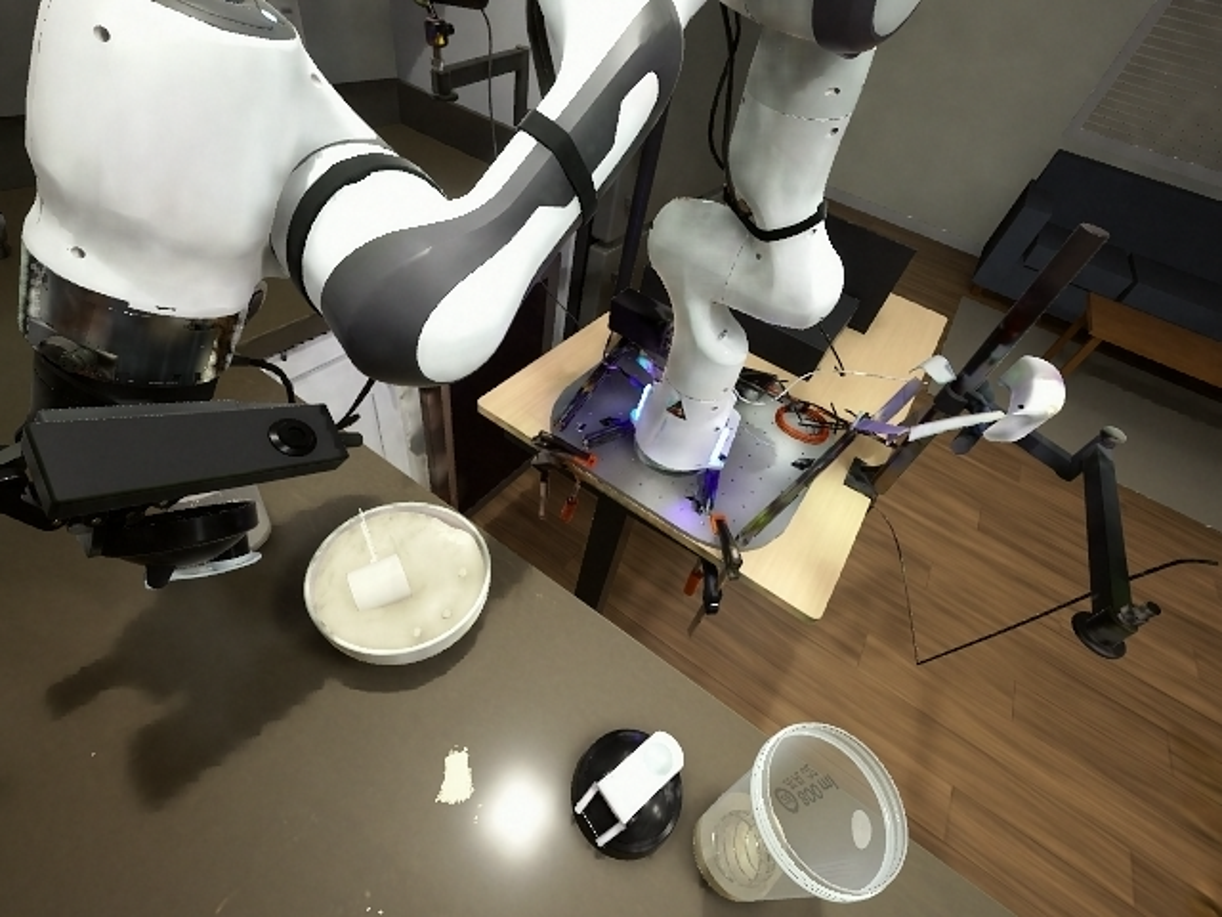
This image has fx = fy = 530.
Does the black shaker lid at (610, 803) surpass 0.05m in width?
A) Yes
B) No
A) Yes
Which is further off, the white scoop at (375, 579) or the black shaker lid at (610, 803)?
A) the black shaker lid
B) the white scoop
B) the white scoop
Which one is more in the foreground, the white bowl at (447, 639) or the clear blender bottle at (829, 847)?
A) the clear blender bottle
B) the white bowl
A) the clear blender bottle
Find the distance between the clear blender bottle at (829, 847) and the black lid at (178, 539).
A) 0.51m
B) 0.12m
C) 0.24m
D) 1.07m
A) 0.51m
